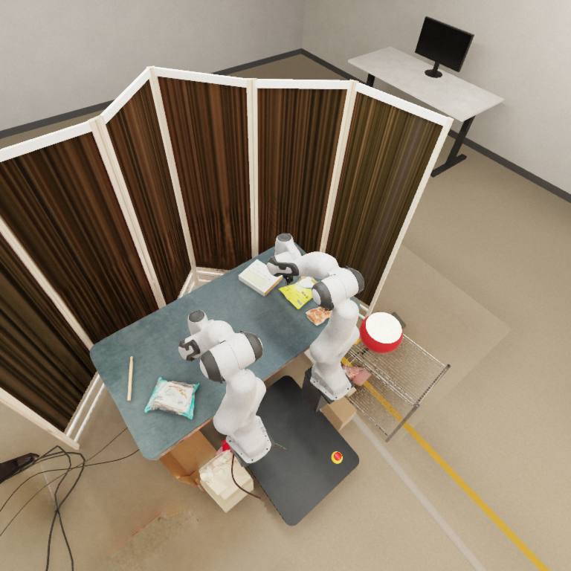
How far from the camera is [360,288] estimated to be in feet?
4.793

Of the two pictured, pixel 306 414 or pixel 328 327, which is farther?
pixel 306 414

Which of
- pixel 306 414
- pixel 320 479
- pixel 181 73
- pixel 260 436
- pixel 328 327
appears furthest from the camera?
pixel 306 414

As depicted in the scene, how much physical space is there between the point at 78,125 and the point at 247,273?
1.157 meters

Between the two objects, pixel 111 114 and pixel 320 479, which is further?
pixel 320 479

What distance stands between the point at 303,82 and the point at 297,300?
114.8 centimetres

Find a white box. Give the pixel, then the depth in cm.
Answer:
[259,279], 226.4 cm

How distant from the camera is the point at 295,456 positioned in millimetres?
2233

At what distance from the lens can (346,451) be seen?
226.5cm

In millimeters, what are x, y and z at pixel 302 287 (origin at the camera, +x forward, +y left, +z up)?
(2239, -101, -11)

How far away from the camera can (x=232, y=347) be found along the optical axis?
1.222 metres

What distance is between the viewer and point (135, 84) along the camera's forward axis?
5.573 ft

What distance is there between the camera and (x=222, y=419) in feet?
4.578

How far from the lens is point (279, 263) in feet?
5.478

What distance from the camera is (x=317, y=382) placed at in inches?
74.90

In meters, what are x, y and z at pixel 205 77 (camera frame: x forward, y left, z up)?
(1.791, 0.386, 1.003)

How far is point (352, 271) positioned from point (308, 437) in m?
1.314

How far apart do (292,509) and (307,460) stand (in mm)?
270
